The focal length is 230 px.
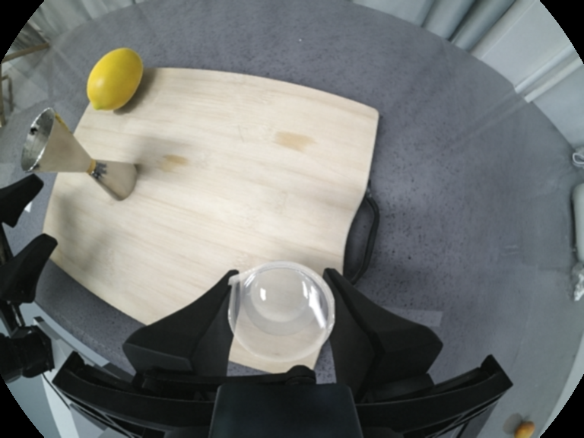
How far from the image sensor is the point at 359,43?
0.804 feet

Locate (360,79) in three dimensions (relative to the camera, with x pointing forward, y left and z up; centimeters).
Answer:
(23.4, -8.3, 17.1)

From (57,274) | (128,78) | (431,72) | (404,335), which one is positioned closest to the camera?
(404,335)

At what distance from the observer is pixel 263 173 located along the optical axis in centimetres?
19.2

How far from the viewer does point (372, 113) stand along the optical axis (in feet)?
0.68

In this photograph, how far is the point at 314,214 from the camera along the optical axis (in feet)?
0.62

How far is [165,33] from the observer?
0.789 ft

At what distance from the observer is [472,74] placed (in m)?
0.26

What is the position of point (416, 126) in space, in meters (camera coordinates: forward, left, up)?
(0.229, -0.148, 0.110)

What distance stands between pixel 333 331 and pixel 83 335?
0.32m

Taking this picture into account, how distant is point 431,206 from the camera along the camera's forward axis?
0.22 m

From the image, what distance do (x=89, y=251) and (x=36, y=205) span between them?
0.20 meters

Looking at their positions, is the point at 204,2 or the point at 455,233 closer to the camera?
the point at 455,233

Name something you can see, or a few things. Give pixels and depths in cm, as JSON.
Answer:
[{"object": "clear beaker", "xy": [274, 312], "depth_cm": 12.2}, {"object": "yellow lemon", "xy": [122, 71], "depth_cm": 15.5}, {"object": "silver metal jigger", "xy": [65, 150], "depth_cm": 9.5}]

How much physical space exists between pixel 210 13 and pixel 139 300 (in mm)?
422

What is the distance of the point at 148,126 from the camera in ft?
0.64

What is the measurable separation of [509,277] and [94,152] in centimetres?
56.3

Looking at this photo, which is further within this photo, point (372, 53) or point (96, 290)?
point (372, 53)
